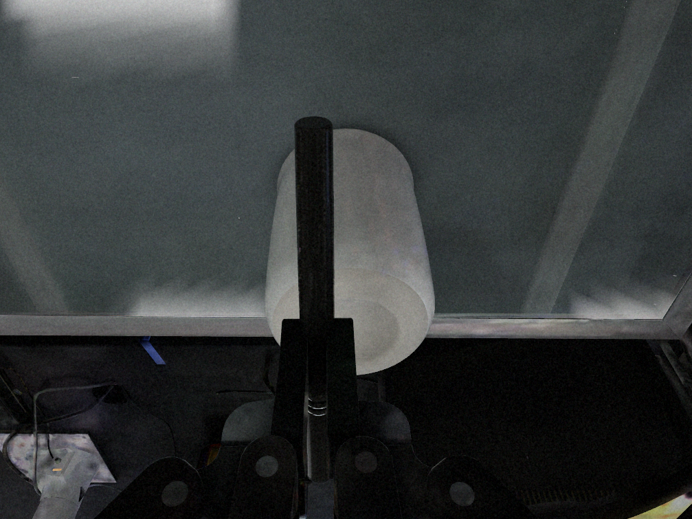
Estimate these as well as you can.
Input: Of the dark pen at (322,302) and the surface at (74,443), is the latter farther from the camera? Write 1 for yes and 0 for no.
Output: 1
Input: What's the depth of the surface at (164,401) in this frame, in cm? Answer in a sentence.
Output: The range from the camera to the surface at (164,401) is 134.1 centimetres.
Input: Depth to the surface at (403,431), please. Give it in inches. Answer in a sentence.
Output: The distance between the lens and the surface at (403,431) is 4.4 inches.
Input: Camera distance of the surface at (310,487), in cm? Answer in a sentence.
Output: The surface at (310,487) appears at a camera distance of 167.3 centimetres.
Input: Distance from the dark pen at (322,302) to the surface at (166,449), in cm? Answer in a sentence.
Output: The real-world distance between the surface at (166,449) and the dark pen at (322,302) is approximately 160.0 centimetres.
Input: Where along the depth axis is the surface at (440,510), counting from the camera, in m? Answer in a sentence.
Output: The surface at (440,510) appears at a camera distance of 0.094 metres.
